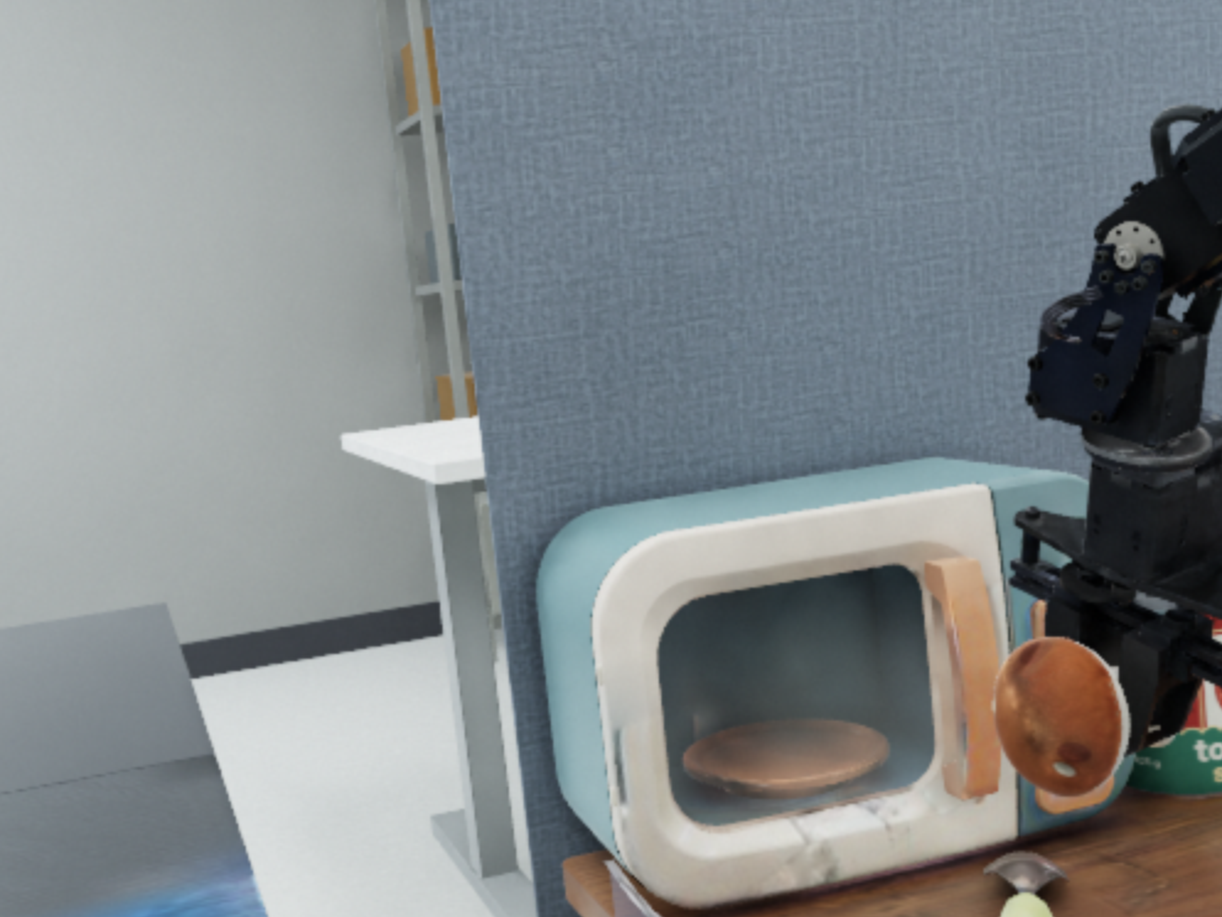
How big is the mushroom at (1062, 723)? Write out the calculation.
Actual size ≈ 5.1 cm
Edge pixels: (1062, 637), (1062, 795)
Apparent size = 795 − 637 = 158 px
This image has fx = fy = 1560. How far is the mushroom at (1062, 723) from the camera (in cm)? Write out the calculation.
Distance from the camera = focal length × actual size ÷ apparent size = 1560 × 5.1 ÷ 158 = 50.4 cm
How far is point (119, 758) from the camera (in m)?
0.752
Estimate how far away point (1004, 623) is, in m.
0.637
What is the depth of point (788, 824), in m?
0.618
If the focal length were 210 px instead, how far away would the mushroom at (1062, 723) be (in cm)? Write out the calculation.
Distance from the camera = focal length × actual size ÷ apparent size = 210 × 5.1 ÷ 158 = 6.8 cm
